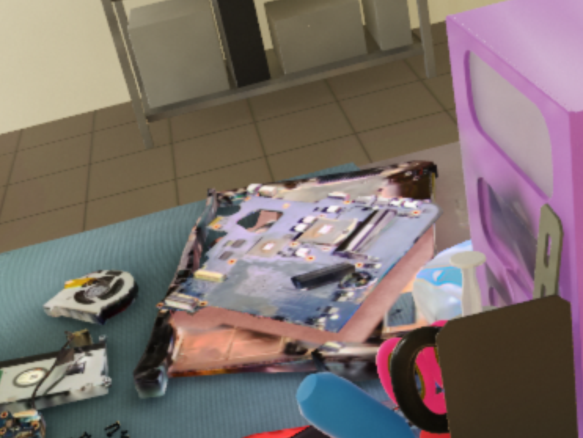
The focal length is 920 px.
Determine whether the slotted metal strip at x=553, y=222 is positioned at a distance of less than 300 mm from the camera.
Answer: No.
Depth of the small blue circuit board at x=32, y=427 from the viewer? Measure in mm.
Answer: 683
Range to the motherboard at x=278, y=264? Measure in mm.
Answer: 802
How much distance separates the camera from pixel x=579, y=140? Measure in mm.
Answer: 357
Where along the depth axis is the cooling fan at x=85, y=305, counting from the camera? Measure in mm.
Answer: 833
